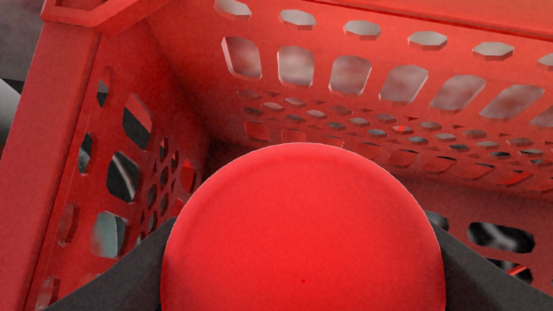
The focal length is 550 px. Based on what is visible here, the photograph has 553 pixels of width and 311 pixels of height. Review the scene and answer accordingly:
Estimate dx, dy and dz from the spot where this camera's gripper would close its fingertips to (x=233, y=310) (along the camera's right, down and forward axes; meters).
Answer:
(-0.013, 0.009, -0.027)

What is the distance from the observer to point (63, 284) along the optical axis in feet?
0.414

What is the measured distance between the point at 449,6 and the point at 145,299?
8.8 centimetres

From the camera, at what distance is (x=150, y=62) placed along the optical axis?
15.8 centimetres

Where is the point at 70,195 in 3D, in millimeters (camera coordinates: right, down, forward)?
(-45, 9, 122)

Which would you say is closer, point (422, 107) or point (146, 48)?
point (146, 48)

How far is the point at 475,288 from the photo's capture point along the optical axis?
0.087 meters

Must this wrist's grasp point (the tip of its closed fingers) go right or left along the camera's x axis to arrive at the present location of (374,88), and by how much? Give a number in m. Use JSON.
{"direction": "right", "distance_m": 0.025}

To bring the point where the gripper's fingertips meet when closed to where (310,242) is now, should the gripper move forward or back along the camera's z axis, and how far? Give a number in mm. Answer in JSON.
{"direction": "back", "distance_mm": 24}

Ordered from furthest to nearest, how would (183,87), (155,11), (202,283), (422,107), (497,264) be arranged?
(497,264), (183,87), (422,107), (155,11), (202,283)

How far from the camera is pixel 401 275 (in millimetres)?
101

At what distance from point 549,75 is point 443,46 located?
0.096 ft

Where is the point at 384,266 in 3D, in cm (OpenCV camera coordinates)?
(2.0, 2.0, 10.2)

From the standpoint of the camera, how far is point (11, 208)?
11.1cm

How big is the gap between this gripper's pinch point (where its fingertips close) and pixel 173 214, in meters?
0.135

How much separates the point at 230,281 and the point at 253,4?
0.217ft

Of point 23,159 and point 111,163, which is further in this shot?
point 111,163

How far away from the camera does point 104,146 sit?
0.444 ft

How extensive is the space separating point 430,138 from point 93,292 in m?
0.146

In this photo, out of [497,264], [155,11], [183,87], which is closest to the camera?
[155,11]

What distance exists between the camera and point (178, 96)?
194 millimetres

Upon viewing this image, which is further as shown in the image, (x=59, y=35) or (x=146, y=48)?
(x=146, y=48)

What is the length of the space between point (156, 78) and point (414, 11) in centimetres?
8.0

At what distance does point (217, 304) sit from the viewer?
0.100m

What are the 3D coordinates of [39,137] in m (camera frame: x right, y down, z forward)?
(-0.050, -0.004, 0.115)

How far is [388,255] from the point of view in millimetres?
102

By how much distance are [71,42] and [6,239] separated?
0.043 m
